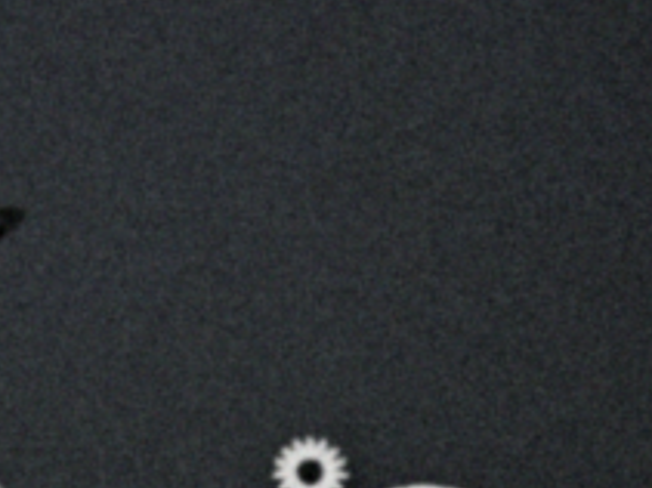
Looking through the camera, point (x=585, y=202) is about one hundred thirty centimetres away.
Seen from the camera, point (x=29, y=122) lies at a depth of one hundred thirty-two centimetres.
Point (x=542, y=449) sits one hundred twenty-three centimetres from the camera.
